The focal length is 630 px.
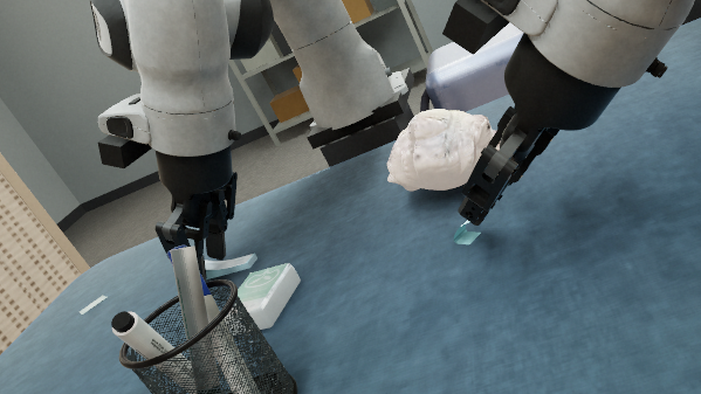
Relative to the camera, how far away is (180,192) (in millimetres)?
681

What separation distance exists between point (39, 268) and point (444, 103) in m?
0.949

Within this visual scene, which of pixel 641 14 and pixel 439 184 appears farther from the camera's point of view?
pixel 439 184

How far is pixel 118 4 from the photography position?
630 millimetres

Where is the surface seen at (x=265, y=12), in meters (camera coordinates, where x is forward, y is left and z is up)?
(0.711, 0.090, 0.201)

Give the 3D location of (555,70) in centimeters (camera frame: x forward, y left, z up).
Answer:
(38.5, -12.9, 7.9)

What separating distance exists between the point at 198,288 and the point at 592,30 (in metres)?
0.309

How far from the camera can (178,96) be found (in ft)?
2.037

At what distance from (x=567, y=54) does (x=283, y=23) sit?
719 millimetres

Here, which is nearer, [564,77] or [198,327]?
[564,77]

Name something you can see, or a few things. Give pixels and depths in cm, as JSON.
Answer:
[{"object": "white marker", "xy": [153, 343], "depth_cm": 41.5}, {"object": "pale pink lumpy mass", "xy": [435, 160], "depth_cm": 61.1}]

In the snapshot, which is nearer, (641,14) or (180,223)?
(641,14)

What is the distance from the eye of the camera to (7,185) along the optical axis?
4.699 ft

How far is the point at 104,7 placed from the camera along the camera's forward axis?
2.095ft

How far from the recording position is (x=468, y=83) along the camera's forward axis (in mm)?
1032

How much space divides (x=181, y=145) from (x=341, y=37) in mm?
453

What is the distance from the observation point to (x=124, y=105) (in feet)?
2.232

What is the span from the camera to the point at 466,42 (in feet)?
1.329
